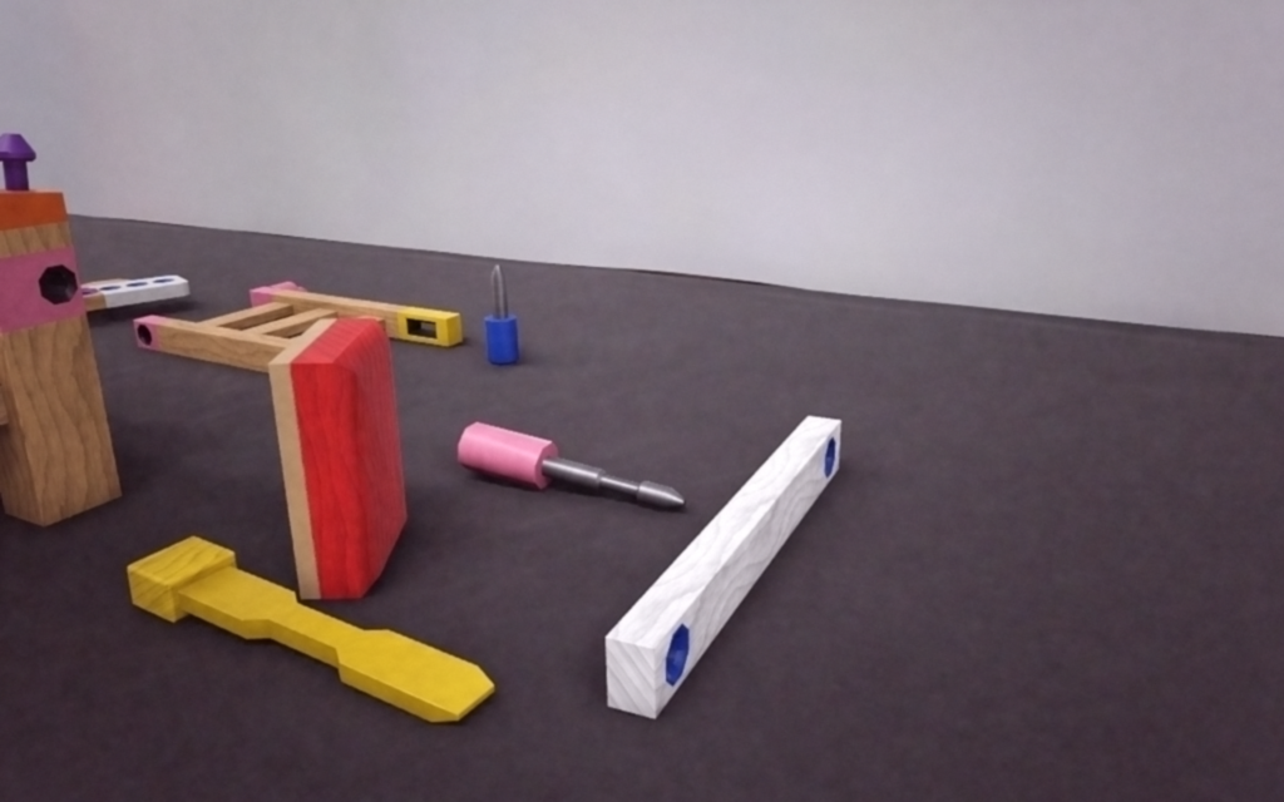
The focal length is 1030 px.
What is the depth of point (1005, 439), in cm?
42.6
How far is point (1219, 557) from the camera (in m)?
0.33
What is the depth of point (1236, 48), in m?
0.54
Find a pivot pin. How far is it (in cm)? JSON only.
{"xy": [514, 447], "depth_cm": 38.0}
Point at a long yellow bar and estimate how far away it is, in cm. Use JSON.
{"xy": [191, 574], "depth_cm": 29.7}
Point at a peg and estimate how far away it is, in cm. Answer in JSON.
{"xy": [497, 332], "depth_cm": 52.9}
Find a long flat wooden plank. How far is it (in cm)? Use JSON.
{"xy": [143, 287], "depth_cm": 65.0}
